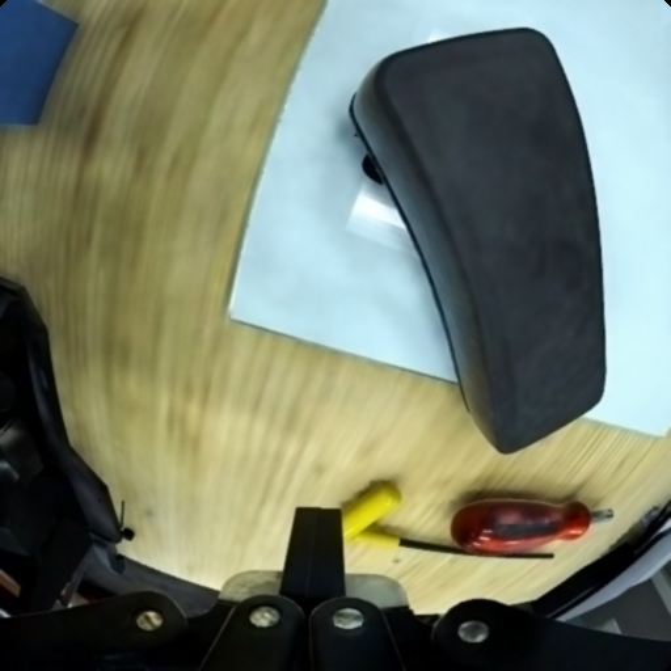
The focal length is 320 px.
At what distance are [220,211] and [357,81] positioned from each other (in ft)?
0.20

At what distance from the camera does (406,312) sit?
107 mm

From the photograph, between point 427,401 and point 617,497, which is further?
point 617,497

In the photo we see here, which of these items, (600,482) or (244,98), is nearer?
(244,98)

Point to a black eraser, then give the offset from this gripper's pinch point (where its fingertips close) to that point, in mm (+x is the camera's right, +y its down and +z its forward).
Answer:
(535, 270), offset (53, -72, -13)

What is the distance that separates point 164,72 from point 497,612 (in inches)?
6.50

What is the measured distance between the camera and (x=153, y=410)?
13.0 cm

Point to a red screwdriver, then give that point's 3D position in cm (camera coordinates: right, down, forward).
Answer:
(468, 523), at (6.6, 9.4, 13.3)

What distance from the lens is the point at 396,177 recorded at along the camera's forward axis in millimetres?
69

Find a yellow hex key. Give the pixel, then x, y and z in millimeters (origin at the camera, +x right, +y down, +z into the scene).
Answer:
(370,507), at (16, 81, 137)

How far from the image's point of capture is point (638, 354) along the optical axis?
4.54 inches

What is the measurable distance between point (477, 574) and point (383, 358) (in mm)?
236

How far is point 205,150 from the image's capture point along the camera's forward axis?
0.292 ft

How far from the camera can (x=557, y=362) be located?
0.265 feet

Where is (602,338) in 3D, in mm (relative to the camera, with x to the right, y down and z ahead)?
(84, 1, 78)

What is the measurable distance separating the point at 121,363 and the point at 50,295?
0.05 metres

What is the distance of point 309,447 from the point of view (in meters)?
0.14

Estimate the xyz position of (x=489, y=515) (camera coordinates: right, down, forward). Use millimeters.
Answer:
(77, 91, 132)

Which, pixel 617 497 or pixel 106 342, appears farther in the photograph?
pixel 617 497

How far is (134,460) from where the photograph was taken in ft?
0.47
